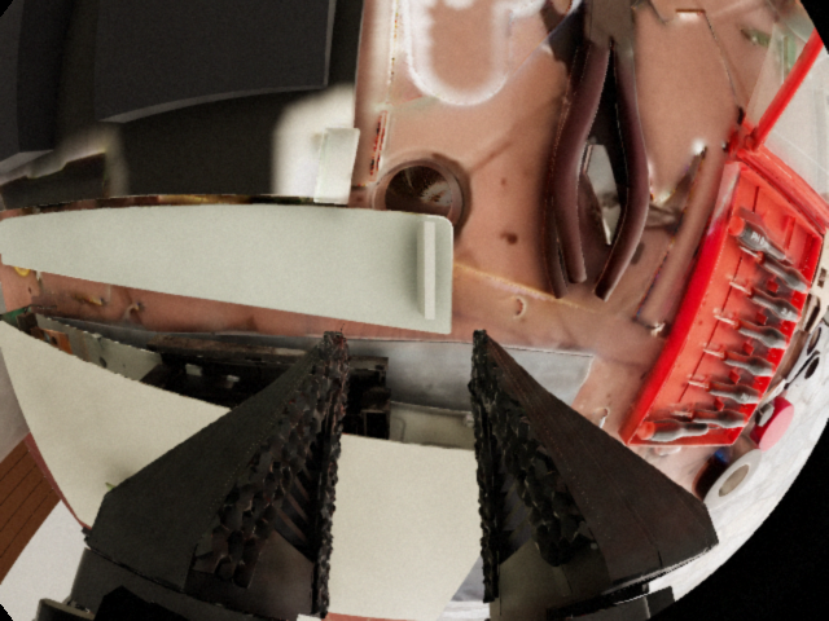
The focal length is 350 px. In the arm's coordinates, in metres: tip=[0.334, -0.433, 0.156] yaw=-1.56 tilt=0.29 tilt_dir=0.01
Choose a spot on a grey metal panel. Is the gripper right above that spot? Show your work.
Grey metal panel: pixel (232, 263)
Where the gripper would land: (411, 289)
Gap right in the image ≈ -0.085 m
Gap up in the image ≈ 0.013 m
Image right, in the arm's axes = (cos(yaw), sin(yaw)) = (cos(-1.56), sin(-1.56)) = (0.011, -1.000)
Image up, in the arm's axes = (-sin(yaw), cos(yaw)) = (1.000, 0.011)
Move = gap right × image right + gap up × image up = -0.085 × (0.011, -1.000) + 0.013 × (1.000, 0.011) = (0.012, 0.085) m
New position = tip + move = (0.334, -0.433) + (0.012, 0.085) = (0.346, -0.348) m
Distance to move = √(0.012² + 0.085²) = 0.086 m
Lined up (within 0.02 m)? 0.086 ≥ 0.02, so no
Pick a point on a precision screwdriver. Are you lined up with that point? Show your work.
Precision screwdriver: pixel (784, 308)
Where the gripper would land: (411, 289)
Gap right in the image ≈ 0.255 m
Gap up in the image ≈ 0.000 m
Image right, in the arm's axes = (cos(yaw), sin(yaw)) = (cos(-1.56), sin(-1.56)) = (0.011, -1.000)
Image up, in the arm's axes = (-sin(yaw), cos(yaw)) = (1.000, 0.011)
Move = gap right × image right + gap up × image up = 0.255 × (0.011, -1.000) + 0.000 × (1.000, 0.011) = (0.003, -0.255) m
New position = tip + move = (0.334, -0.433) + (0.003, -0.255) = (0.337, -0.688) m
Distance to move = √(0.003² + (-0.255)²) = 0.255 m
Lined up (within 0.02 m)? 0.255 ≥ 0.02, so no
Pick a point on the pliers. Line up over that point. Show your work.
Pliers: pixel (587, 64)
Where the gripper would land: (411, 289)
Gap right in the image ≈ 0.076 m
Gap up in the image ≈ 0.108 m
Image right, in the arm's axes = (cos(yaw), sin(yaw)) = (cos(-1.56), sin(-1.56)) = (0.011, -1.000)
Image up, in the arm's axes = (-sin(yaw), cos(yaw)) = (1.000, 0.011)
Move = gap right × image right + gap up × image up = 0.076 × (0.011, -1.000) + 0.108 × (1.000, 0.011) = (0.109, -0.075) m
New position = tip + move = (0.334, -0.433) + (0.109, -0.075) = (0.443, -0.508) m
Distance to move = √(0.109² + (-0.075)²) = 0.132 m
Already lined up (within 0.02 m)? 0.132 ≥ 0.02, so no
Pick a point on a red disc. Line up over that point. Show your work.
Red disc: pixel (762, 435)
Where the gripper would land: (411, 289)
Gap right in the image ≈ 0.320 m
Gap up in the image ≈ -0.123 m
Image right, in the arm's axes = (cos(yaw), sin(yaw)) = (cos(-1.56), sin(-1.56)) = (0.011, -1.000)
Image up, in the arm's axes = (-sin(yaw), cos(yaw)) = (1.000, 0.011)
Move = gap right × image right + gap up × image up = 0.320 × (0.011, -1.000) + (-0.123) × (1.000, 0.011) = (-0.119, -0.321) m
New position = tip + move = (0.334, -0.433) + (-0.119, -0.321) = (0.215, -0.754) m
Distance to move = √((-0.119)² + (-0.321)²) = 0.342 m
Already lined up (within 0.02 m)? 0.342 ≥ 0.02, so no
